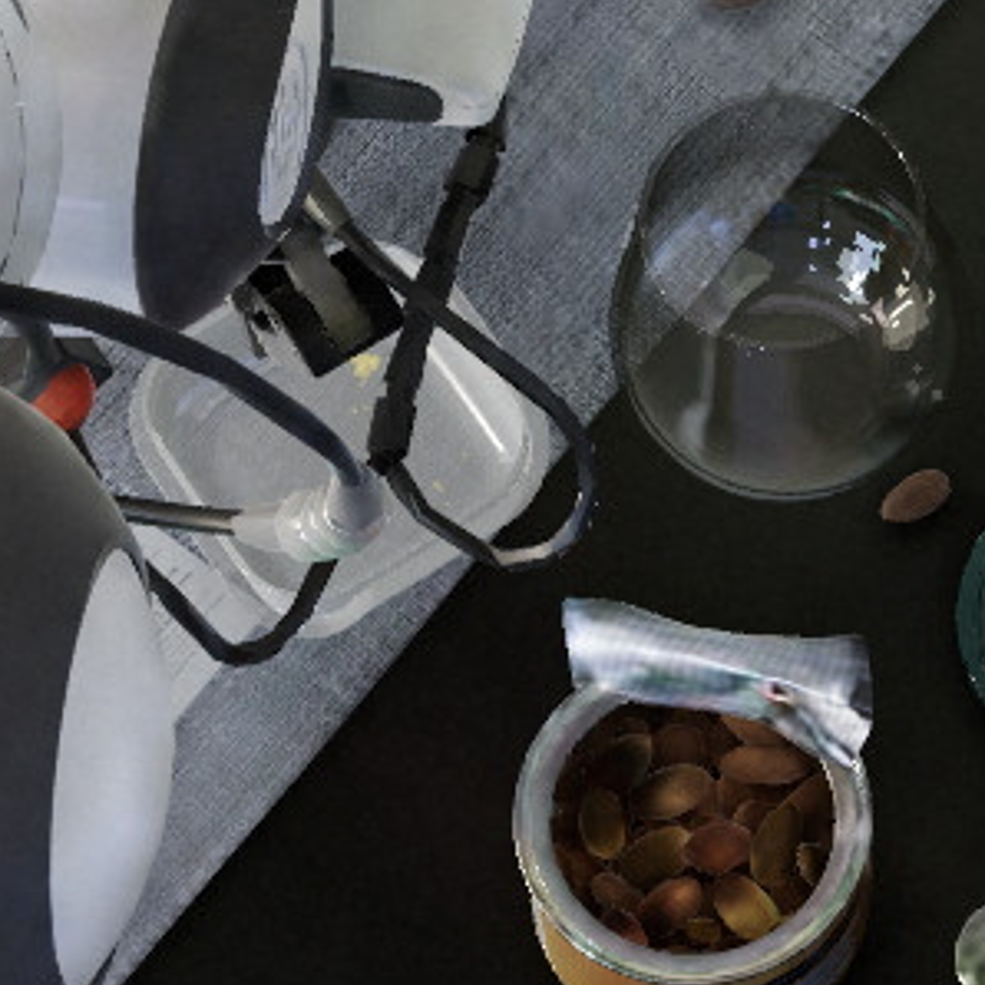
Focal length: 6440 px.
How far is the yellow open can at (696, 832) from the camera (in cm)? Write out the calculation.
Actual size ≈ 8.6 cm
Edges: (512, 806), (869, 857)
Size in the image = √((869 − 512)² + (857 − 806)²) = 361 px
Distance from the camera = focal length × actual size ÷ size in the image = 6440 × 8.6 ÷ 361 = 153.4 cm
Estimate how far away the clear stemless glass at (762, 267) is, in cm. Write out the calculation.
Actual size ≈ 10.6 cm
Edges: (688, 119), (872, 486)
Size in the image = √((872 − 688)² + (486 − 119)²) = 411 px
Distance from the camera = focal length × actual size ÷ size in the image = 6440 × 10.6 ÷ 411 = 166.1 cm
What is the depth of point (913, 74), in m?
1.677
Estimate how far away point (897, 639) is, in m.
1.620
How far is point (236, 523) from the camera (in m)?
1.169
